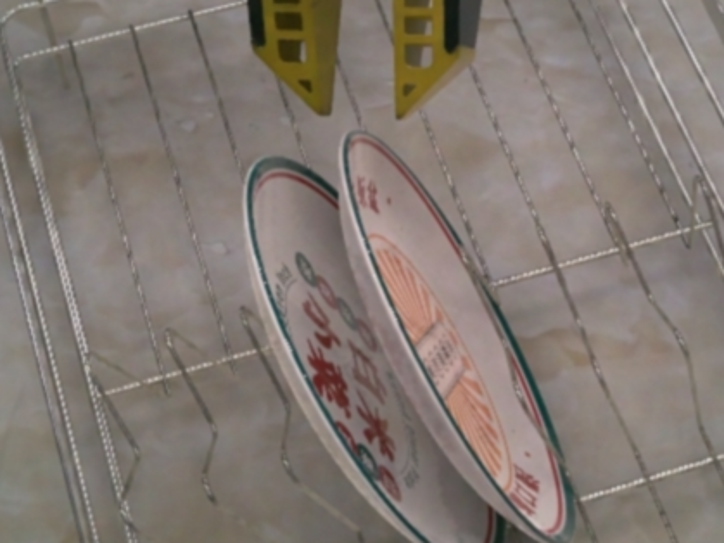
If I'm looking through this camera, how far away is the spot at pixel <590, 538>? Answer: 30 inches
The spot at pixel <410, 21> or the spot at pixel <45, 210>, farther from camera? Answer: the spot at pixel <45, 210>
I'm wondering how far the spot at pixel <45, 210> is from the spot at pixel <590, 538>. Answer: 11 inches
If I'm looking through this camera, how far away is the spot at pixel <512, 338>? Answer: 31 inches
